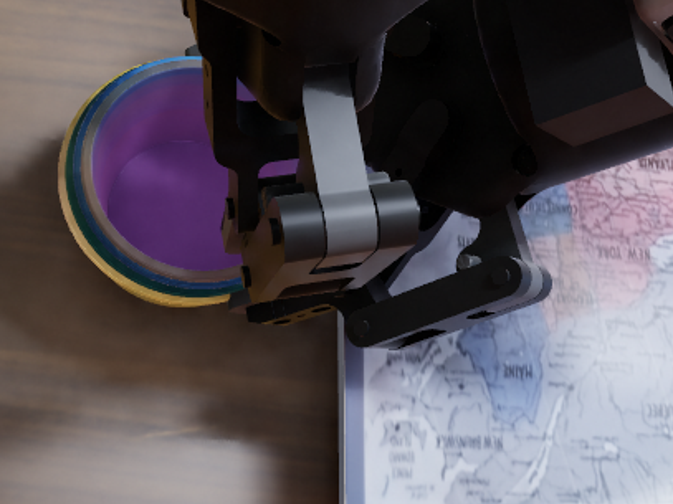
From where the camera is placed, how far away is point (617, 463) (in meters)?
0.42

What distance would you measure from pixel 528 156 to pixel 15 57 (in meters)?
0.21

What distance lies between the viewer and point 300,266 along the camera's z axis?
0.20 m

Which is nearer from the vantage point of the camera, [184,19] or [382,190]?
[382,190]

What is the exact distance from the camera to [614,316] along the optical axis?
0.44 m

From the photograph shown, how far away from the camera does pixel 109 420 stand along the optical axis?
1.269ft

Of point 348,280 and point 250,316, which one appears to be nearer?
point 348,280

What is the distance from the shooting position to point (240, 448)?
0.39 metres

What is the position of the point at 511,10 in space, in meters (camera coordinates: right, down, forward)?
(0.039, -0.054, 0.251)

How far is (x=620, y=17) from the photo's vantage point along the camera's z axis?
0.24 m

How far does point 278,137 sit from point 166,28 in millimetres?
218

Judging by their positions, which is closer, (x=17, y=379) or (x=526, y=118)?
(x=526, y=118)

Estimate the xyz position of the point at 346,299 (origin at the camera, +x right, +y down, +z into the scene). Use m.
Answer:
(0.003, 0.015, 0.347)

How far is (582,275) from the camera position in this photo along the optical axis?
17.25 inches

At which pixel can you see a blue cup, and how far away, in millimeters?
(76, 149), 353 millimeters

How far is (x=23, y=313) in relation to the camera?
391 mm

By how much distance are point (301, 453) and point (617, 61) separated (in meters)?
0.21

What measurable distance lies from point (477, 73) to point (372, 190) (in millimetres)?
144
